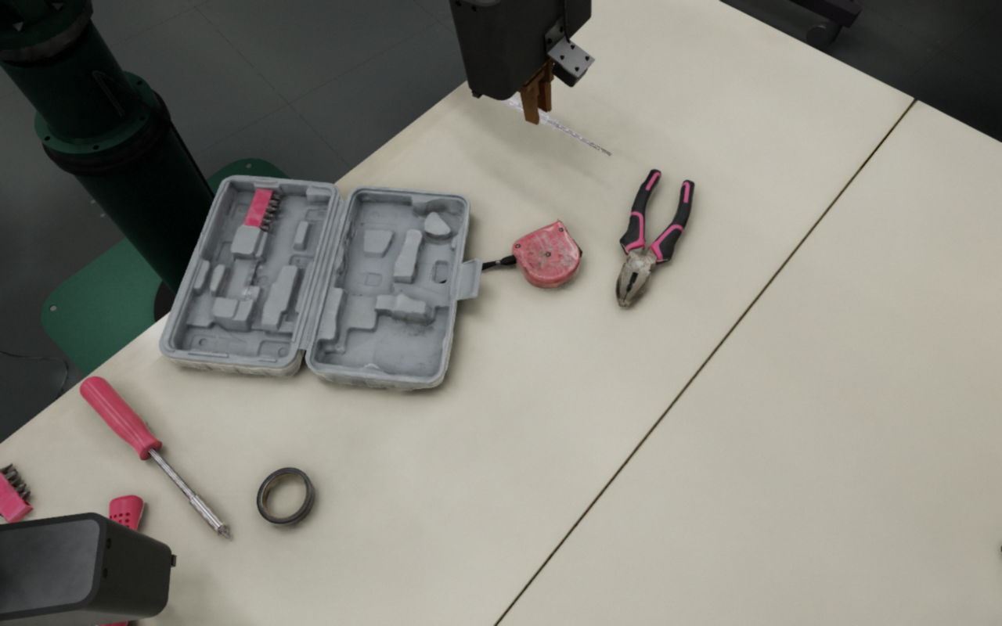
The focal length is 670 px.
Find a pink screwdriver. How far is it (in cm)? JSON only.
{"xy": [104, 390], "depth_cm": 54.4}
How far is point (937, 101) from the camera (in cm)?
177.0
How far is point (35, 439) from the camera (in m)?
0.548
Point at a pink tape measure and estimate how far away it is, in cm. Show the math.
Pixel: (546, 267)
Endpoints: (517, 239), (551, 288)
Apparent span = sqrt((551 - 517)^2 + (288 - 239)^2) = 60 px
Physical span ≈ 5.7 cm
Distance = focal length * physical span / apparent span = 670 * 5.7 / 60 = 63.6 cm
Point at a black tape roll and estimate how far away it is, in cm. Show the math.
Pixel: (284, 522)
Endpoints: (266, 478), (305, 517)
Apparent span = sqrt((305 - 266)^2 + (517 - 478)^2) = 55 px
Physical span ≈ 4.3 cm
Distance = focal length * physical span / apparent span = 670 * 4.3 / 55 = 52.4 cm
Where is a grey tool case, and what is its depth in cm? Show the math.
Pixel: (383, 292)
Endpoints: (187, 266), (476, 296)
Apparent span = sqrt((476 - 187)^2 + (296 - 266)^2) = 291 px
Physical span ≈ 26.4 cm
Distance = focal length * physical span / apparent span = 670 * 26.4 / 291 = 60.8 cm
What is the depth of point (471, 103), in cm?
73.2
